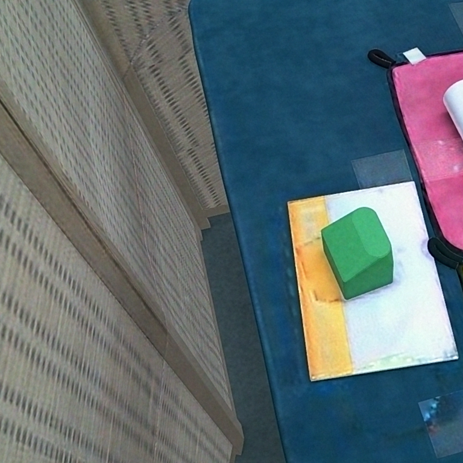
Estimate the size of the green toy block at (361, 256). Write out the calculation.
Actual size ≈ 8.1 cm
Endpoints: (344, 216), (375, 289)
Size in the image = √((375 - 344)² + (289 - 216)²) = 79 px
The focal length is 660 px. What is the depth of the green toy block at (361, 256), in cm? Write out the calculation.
Distance = focal length · actual size / size in the image = 660 · 8.1 / 79 = 67.7 cm
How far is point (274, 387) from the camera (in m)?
0.632
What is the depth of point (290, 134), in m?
0.792
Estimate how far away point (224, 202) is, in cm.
154.7
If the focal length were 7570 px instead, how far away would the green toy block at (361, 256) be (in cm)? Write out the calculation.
Distance = focal length · actual size / size in the image = 7570 · 8.1 / 79 = 776.2 cm
